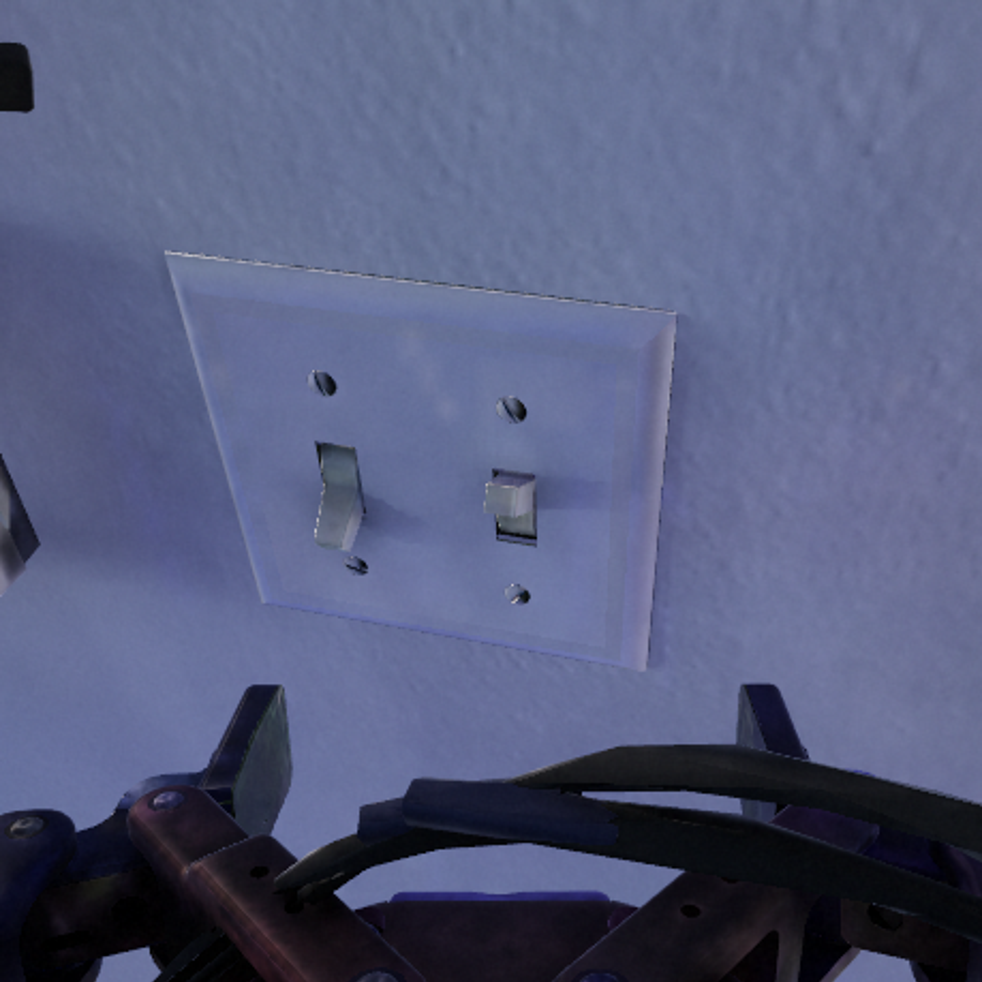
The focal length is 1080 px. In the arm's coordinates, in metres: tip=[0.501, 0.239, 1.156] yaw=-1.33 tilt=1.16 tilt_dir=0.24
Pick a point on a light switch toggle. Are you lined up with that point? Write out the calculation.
Light switch toggle: pixel (345, 482)
Where the gripper would land if lowered straight down: below the picture
Error right in the picture ~ -0.045 m
Error up in the picture ~ 0.070 m
Picture right, in the arm's axes = (cos(yaw), sin(yaw)) = (cos(-1.33), sin(-1.33)) = (0.238, -0.971)
Picture up, in the arm's axes = (-sin(yaw), cos(yaw)) = (0.971, 0.238)
Move = error right * picture right + error up * picture up = -0.045 * (0.238, -0.971) + 0.070 * (0.971, 0.238) = (0.057, 0.060) m
Target = tip + move = (0.501, 0.239) + (0.057, 0.060) = (0.558, 0.299) m
Distance to move = sqrt(0.057**2 + 0.060**2) = 0.083 m
Lined up (within 0.02 m)? 0.083 >= 0.02, so no
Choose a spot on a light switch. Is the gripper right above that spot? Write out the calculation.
Light switch: pixel (287, 392)
Where the gripper would land if lowered straight down: below the picture
Error right in the picture ~ -0.055 m
Error up in the picture ~ 0.072 m
Picture right, in the arm's axes = (cos(yaw), sin(yaw)) = (cos(-1.33), sin(-1.33)) = (0.238, -0.971)
Picture up, in the arm's axes = (-sin(yaw), cos(yaw)) = (0.971, 0.238)
Move = error right * picture right + error up * picture up = -0.055 * (0.238, -0.971) + 0.072 * (0.971, 0.238) = (0.057, 0.071) m
Target = tip + move = (0.501, 0.239) + (0.057, 0.071) = (0.558, 0.310) m
Distance to move = sqrt(0.057**2 + 0.071**2) = 0.091 m
Lined up (within 0.02 m)? 0.091 >= 0.02, so no
